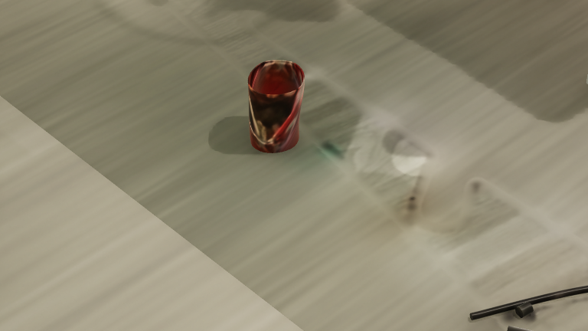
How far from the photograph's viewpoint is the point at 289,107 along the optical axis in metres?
1.44

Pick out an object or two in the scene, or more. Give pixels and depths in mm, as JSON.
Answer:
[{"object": "dark red open cylinder", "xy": [276, 104], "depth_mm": 1434}]

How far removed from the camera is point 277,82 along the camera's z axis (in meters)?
1.50

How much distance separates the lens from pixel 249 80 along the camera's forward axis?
4.770 feet

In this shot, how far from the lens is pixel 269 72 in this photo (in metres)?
1.48

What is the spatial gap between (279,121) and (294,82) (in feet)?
0.20

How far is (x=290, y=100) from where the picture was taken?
1.44 meters

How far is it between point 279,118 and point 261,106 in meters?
0.03

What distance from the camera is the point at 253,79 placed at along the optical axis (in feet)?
4.82

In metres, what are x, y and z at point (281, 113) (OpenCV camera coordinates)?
(-0.014, -0.057, 1.445)

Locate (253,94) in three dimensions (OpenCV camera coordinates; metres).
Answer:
(-0.044, -0.077, 1.434)

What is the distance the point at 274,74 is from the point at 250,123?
6.4 cm

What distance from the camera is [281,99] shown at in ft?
4.69

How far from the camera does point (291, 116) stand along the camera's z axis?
1456mm

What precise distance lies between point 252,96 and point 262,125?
38 millimetres
